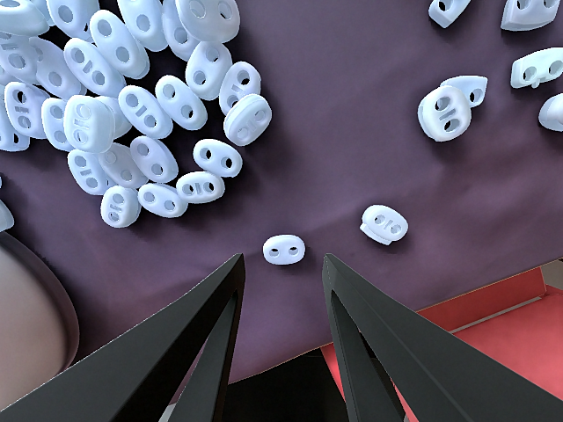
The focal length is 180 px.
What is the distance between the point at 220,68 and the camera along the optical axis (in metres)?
0.071

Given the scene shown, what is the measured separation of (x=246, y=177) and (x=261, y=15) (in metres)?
0.067

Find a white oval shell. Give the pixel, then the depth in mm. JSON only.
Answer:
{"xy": [274, 258], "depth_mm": 93}

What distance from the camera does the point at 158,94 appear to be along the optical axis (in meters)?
0.074

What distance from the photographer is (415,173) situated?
8.9 centimetres

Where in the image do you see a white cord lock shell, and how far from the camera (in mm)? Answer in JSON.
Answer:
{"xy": [149, 157], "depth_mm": 81}

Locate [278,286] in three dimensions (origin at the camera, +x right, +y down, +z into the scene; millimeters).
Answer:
(-2, 46, 106)

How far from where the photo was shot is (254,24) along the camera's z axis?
7.4 cm

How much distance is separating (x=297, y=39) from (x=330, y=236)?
0.094m

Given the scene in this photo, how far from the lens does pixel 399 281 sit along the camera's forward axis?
0.105 meters

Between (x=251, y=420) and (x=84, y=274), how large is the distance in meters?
0.733

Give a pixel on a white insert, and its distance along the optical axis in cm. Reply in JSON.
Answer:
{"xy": [534, 61], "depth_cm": 7.3}

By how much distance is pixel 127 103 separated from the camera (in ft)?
0.248

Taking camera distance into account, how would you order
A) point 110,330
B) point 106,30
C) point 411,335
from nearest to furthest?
point 411,335 → point 106,30 → point 110,330

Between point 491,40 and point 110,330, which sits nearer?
point 491,40

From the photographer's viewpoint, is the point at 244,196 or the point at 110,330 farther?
the point at 110,330

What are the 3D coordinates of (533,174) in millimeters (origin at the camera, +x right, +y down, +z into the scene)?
(127, -18, 89)

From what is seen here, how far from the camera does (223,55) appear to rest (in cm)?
7.0

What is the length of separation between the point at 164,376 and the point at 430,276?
0.432 ft

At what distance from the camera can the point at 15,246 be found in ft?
0.316
